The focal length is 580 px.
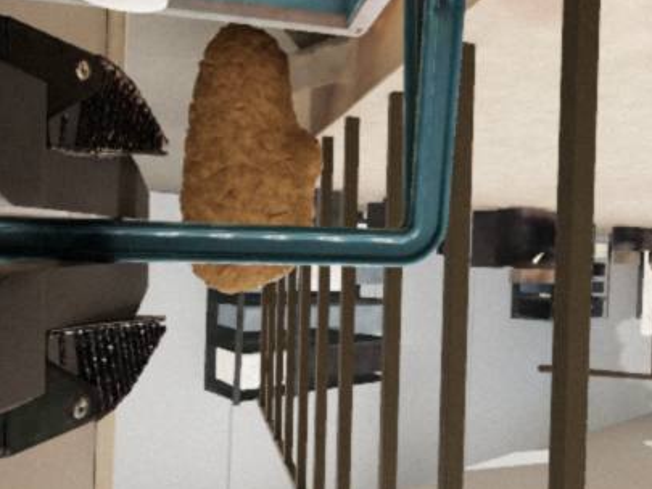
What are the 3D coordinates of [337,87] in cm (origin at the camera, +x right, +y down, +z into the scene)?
(3.2, -39.6, 149.3)

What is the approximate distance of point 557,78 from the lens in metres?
1.003

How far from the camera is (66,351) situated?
0.464 ft

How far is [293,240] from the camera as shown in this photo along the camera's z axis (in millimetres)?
178

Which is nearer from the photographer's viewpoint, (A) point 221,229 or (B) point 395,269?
(A) point 221,229

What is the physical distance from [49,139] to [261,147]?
4.303 feet

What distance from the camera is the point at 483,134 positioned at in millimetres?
1510

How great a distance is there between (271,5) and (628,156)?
167.3 centimetres

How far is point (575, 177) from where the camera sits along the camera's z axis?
2.051 ft

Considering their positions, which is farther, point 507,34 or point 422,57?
point 507,34

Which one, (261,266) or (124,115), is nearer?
(124,115)

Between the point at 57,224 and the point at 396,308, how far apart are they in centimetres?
102.6

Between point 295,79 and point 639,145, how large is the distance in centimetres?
95.6

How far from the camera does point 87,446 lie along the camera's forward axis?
2.540ft

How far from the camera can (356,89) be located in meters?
1.308

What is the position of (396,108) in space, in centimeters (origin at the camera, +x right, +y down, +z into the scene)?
(14.3, -27.1, 116.3)

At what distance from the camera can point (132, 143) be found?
0.170 metres

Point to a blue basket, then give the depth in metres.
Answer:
(443, 4), 0.170 metres
